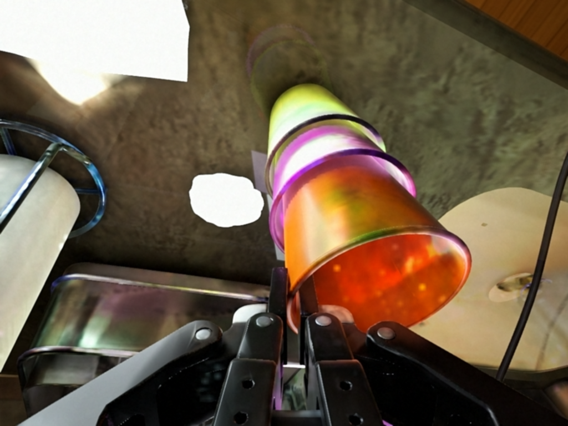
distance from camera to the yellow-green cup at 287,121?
22.0 cm
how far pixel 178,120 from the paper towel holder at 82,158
8.4 cm
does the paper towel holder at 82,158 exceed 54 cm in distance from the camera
No
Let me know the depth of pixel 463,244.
12.9 cm
